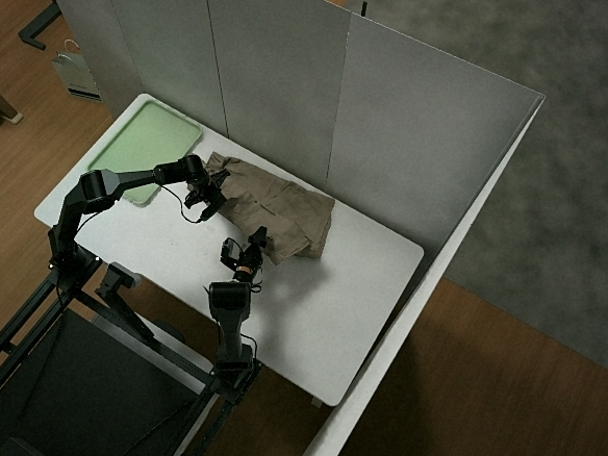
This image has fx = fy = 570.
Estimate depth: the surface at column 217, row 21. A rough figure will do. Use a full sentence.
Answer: The distance from the camera to the surface at column 217, row 21 is 153 centimetres.
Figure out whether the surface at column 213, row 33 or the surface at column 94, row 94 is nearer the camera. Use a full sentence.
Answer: Depth-wise, of the surface at column 94, row 94 and the surface at column 213, row 33, the nearer is the surface at column 213, row 33.
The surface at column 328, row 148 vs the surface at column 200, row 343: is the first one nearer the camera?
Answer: Yes.
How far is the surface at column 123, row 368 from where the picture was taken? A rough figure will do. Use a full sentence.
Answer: Looking through the camera, the surface at column 123, row 368 is about 170 centimetres away.
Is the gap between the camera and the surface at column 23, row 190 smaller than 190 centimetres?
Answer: No.
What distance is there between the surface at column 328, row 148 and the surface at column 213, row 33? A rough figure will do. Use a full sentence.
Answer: As the crow flies, the surface at column 328, row 148 to the surface at column 213, row 33 is 47 centimetres.
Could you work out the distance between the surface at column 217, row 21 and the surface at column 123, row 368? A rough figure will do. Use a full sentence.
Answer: The straight-line distance between the surface at column 217, row 21 and the surface at column 123, row 368 is 103 centimetres.
